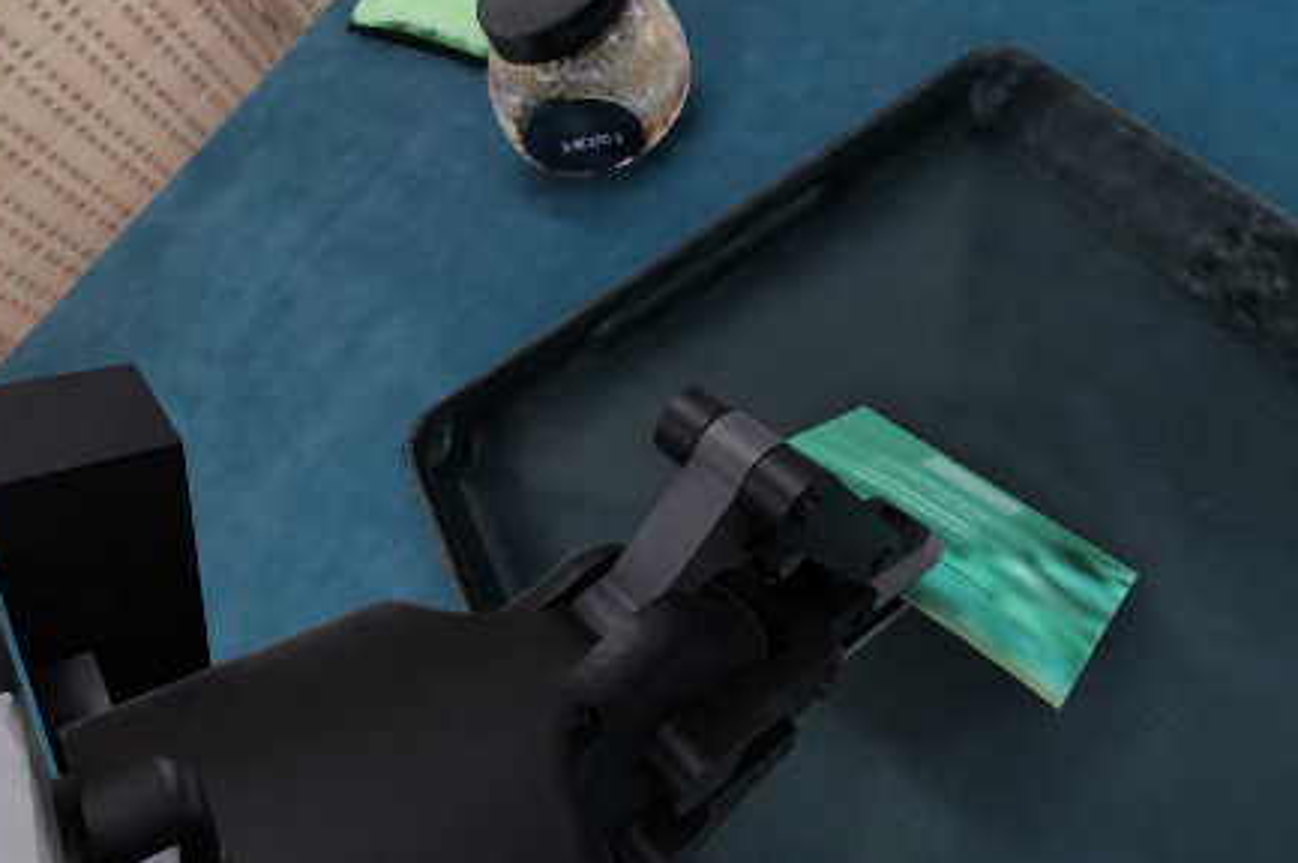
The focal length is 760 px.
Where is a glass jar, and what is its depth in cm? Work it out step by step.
Position in the image: (598, 88)
Opposite edges: (509, 138), (682, 34)
Span in the image = √((682 - 509)² + (138 - 34)²) = 202 px
Actual span ≈ 8.9 cm
Depth = focal length × actual span / span in the image = 760 × 8.9 / 202 = 33.5 cm
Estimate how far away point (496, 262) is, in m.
0.37
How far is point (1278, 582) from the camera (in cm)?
20.9
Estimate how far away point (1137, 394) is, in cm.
24.2
